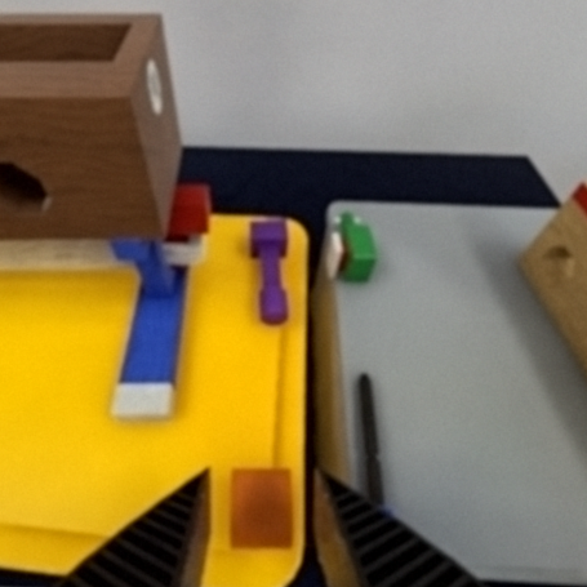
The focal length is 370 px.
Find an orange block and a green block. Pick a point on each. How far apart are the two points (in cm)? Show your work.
Orange block: at (267, 494), depth: about 16.8 cm
Green block: at (364, 254), depth: about 25.9 cm
Difference across the image: about 14.6 cm
Depth difference = 25.9 - 16.8 = 9.1 cm
Total distance = sqrt(difference across the image^2 + depth difference^2) = sqrt(14.6^2 + 9.1^2) = 17.2 cm
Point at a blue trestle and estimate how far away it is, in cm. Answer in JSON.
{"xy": [161, 355], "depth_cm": 22.9}
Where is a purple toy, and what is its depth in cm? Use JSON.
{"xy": [270, 238], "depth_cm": 27.9}
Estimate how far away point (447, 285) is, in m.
0.280
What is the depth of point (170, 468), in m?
0.204
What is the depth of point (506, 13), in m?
0.507
